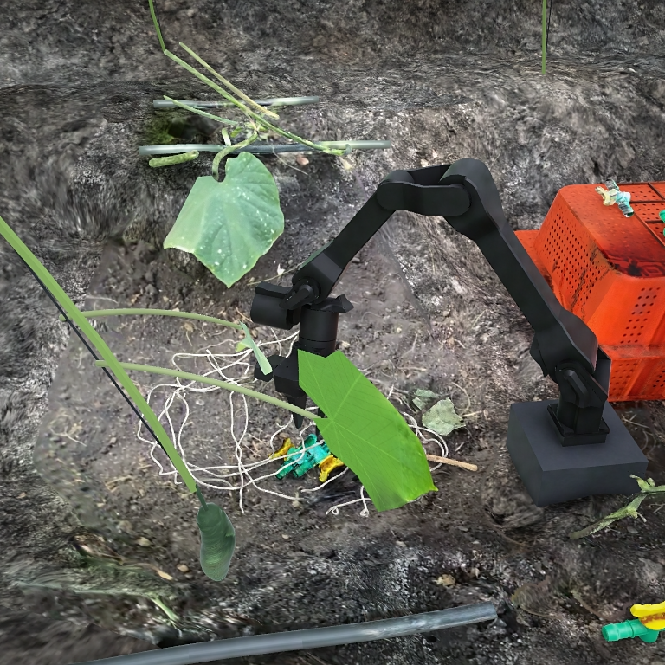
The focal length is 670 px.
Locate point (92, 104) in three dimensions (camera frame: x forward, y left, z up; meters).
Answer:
(1.467, 0.529, 0.502)

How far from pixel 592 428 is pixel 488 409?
10.49 inches

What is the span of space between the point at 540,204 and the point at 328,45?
3.952 feet

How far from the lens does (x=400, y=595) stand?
0.79 meters

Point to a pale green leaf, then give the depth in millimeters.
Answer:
(444, 413), 1125 millimeters

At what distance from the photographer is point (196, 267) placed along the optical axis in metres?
1.32

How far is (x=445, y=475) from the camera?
100.8cm

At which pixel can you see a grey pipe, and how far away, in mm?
(478, 615), 687 mm

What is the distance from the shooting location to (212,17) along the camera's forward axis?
2.37 metres

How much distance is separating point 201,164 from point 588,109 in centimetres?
92.3

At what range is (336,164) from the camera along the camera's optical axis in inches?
56.73

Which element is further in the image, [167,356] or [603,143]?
[603,143]

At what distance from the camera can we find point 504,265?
815 millimetres

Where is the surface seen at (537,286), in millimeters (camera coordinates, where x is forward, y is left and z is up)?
(816, -251, 57)

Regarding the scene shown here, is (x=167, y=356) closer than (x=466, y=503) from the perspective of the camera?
No

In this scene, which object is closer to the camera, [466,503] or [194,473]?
[466,503]

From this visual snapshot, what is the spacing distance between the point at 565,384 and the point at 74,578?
0.65 meters

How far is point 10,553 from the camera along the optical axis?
0.86m

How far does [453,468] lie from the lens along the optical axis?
1.03 m

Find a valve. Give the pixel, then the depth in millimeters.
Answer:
(627,209), 1139 millimeters
